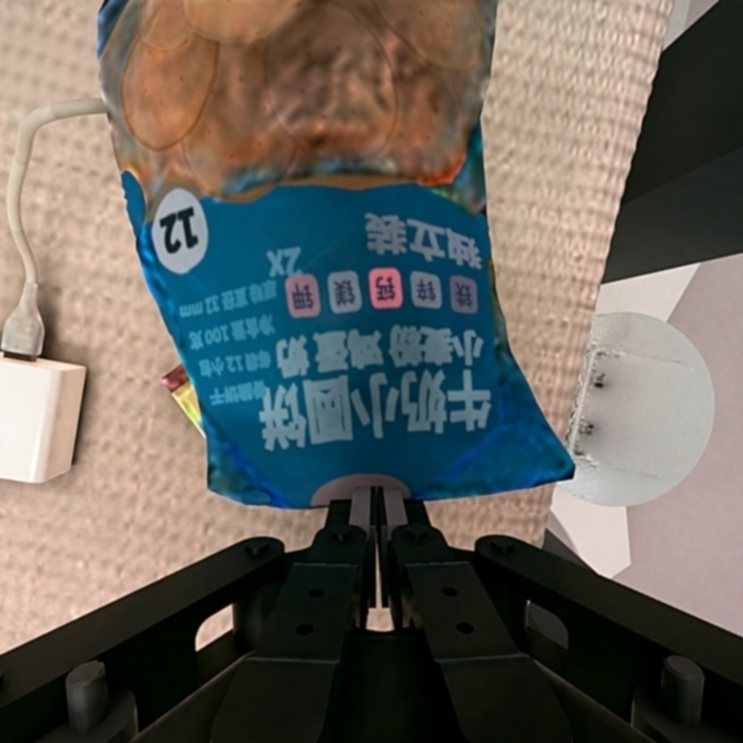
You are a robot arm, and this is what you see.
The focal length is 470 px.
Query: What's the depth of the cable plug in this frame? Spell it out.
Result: Twenty-one centimetres.
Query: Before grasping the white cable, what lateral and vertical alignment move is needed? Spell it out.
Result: Nine centimetres to the left / twelve centimetres up.
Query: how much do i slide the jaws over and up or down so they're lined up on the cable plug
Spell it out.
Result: Sixteen centimetres to the left / five centimetres up.
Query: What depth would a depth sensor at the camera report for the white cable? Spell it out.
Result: Fourteen centimetres.
